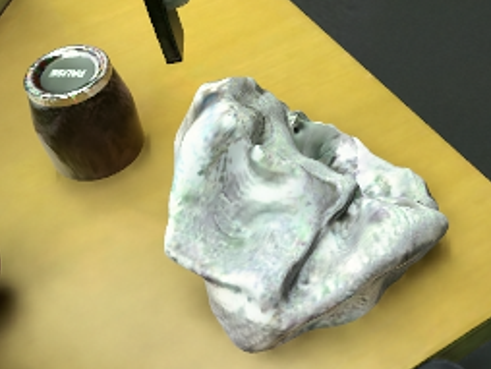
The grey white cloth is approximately 137 millimetres in width.
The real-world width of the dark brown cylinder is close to 66 millimetres.
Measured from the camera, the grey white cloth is 408 millimetres away.
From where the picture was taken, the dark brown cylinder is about 461 millimetres away.
